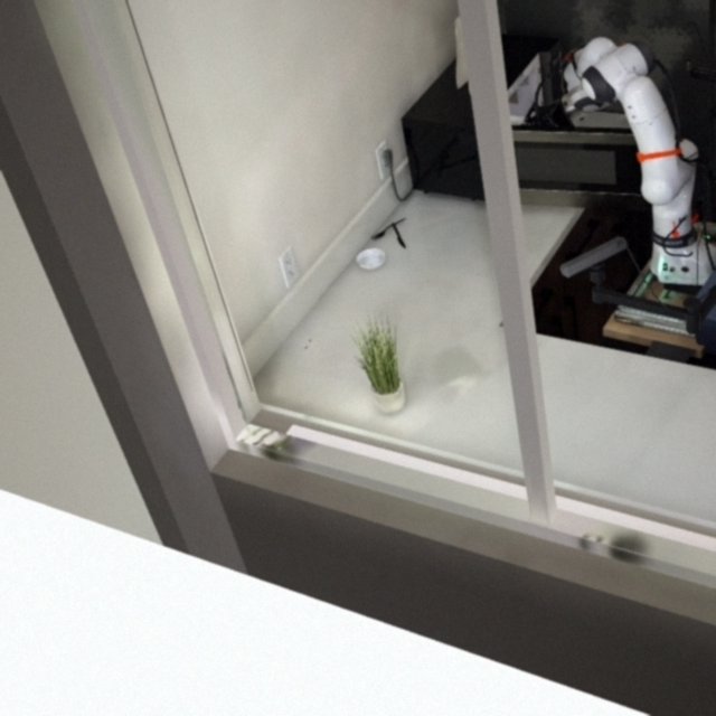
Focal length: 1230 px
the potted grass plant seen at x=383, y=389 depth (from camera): 3.34 m
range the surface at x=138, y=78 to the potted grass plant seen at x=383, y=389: 1.12 m
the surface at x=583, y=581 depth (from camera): 2.69 m
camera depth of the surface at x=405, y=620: 3.16 m
